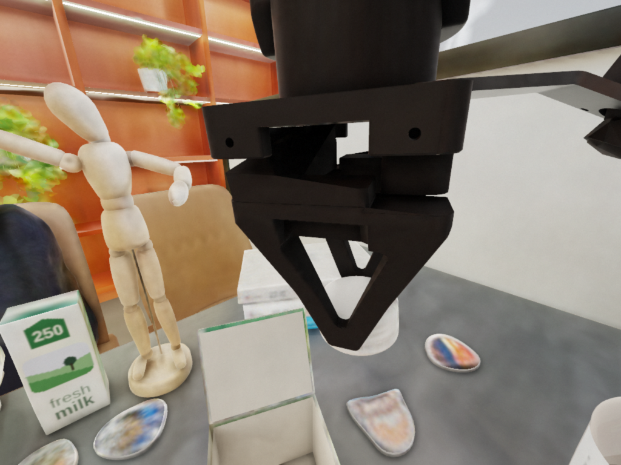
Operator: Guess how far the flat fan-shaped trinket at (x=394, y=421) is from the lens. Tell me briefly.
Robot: Somewhere near 266 mm.
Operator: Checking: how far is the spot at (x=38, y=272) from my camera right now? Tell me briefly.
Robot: Roughly 622 mm.
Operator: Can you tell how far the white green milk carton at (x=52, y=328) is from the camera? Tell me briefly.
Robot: 247 mm.
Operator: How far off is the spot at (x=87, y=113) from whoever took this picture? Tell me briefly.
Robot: 222 mm.
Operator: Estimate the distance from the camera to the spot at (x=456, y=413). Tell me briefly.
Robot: 277 mm from the camera.
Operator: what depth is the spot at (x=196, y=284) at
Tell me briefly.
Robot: 945 mm from the camera.
